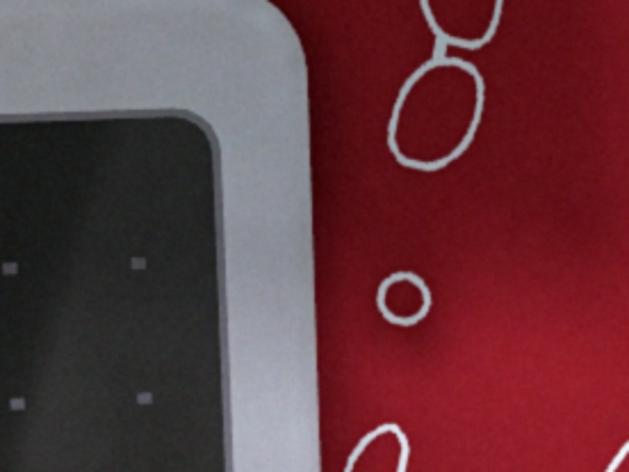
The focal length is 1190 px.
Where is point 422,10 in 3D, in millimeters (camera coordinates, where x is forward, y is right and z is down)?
(155, 14, -29)

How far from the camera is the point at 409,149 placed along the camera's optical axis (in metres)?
0.155

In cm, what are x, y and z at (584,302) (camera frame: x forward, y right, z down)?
(15.6, 3.5, 0.9)

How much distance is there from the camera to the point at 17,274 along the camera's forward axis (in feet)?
0.453

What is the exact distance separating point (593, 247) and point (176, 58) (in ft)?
0.194

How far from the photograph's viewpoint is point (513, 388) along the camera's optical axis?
0.157m

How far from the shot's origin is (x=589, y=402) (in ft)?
0.514

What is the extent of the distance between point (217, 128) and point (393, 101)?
0.089 feet

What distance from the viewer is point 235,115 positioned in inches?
5.49

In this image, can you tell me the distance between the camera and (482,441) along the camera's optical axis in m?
0.157

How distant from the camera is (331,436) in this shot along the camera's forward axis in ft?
0.515

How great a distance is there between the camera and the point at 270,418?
0.141 m

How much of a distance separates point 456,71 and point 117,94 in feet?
0.147

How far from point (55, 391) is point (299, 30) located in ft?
0.181

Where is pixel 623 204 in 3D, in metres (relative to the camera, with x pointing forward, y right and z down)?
(0.156, 0.040, -0.004)

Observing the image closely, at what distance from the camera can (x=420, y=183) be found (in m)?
0.156
